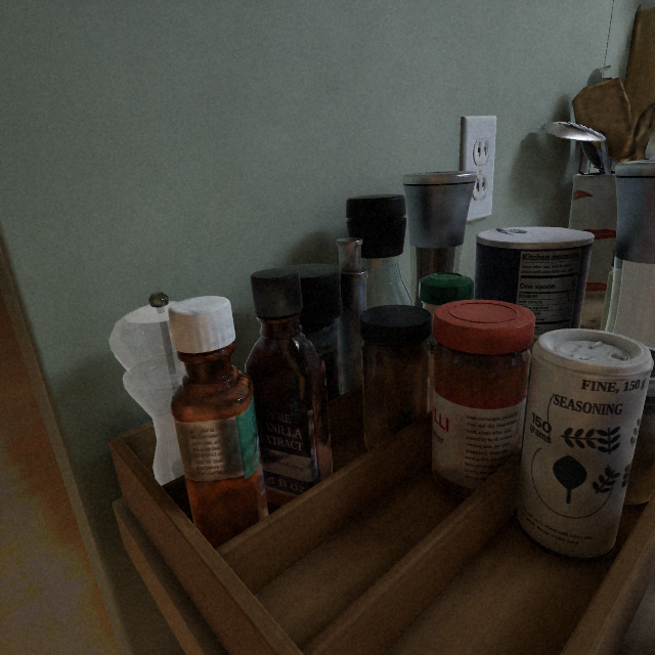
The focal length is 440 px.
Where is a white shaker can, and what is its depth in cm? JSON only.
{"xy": [592, 380], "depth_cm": 19.1}
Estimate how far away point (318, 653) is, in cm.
15.5
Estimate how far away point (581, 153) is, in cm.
68.3
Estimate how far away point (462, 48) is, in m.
0.455
